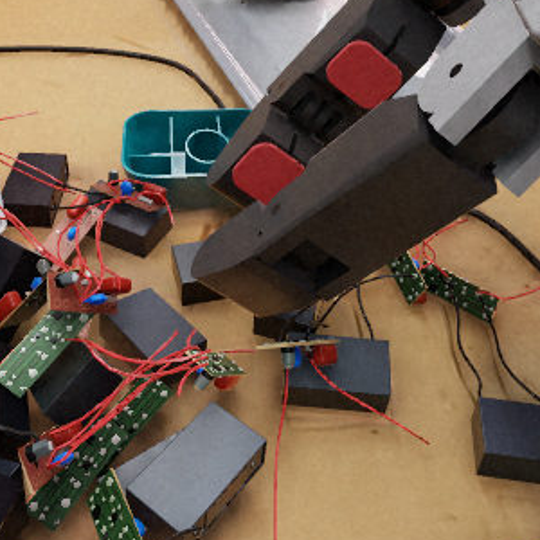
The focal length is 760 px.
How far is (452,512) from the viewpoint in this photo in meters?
0.325

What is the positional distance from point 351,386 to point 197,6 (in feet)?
1.366

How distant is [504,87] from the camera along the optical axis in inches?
9.14

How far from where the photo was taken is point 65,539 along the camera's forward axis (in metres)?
0.310

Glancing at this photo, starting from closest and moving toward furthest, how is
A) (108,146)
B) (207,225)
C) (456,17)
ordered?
(456,17), (207,225), (108,146)

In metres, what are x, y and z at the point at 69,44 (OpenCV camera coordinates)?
(-0.157, -0.176, 0.580)

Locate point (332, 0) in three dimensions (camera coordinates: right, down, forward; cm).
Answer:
(5.6, -24.3, 65.9)

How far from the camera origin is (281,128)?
381mm

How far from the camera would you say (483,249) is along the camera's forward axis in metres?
0.439

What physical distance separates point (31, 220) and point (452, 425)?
0.246 metres

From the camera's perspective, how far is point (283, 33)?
60.9cm

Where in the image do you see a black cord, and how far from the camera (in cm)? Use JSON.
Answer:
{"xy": [510, 238], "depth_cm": 44.0}

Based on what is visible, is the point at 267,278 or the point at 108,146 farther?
the point at 108,146

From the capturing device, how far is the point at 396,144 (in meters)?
0.255

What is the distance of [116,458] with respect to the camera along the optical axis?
1.072 feet

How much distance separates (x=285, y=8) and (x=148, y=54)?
14.7cm

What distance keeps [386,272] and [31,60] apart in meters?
0.321

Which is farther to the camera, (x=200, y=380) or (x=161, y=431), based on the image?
(x=161, y=431)
